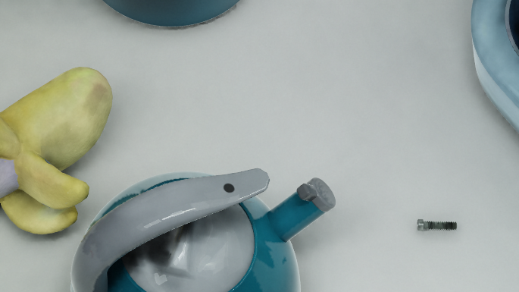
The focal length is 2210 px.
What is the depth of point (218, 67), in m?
1.250
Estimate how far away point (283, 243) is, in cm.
114.8
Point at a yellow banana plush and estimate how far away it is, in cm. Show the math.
Location: (26, 129)
Edge pixels: (24, 229), (66, 71)
Size in pixels = √((66 - 24)² + (229 - 71)²) = 163 px
True size ≈ 8.8 cm
Depth = focal length · true size / size in pixels = 2210 · 8.8 / 163 = 119.3 cm
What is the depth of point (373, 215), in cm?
121.4
